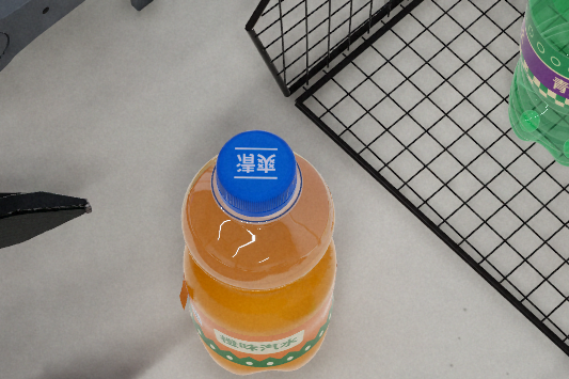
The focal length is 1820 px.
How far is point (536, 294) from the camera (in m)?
0.784
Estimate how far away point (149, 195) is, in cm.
80.7
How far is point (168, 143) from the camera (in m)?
0.817
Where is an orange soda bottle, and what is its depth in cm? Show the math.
Pixel: (251, 308)
Edges: (183, 265), (336, 261)
Apparent size = √((336 - 183)² + (265 - 261)²) = 153 px
Physical size ≈ 5.9 cm
Distance from the camera = focal length × physical size / apparent size = 1820 × 5.9 / 153 = 70.2 cm
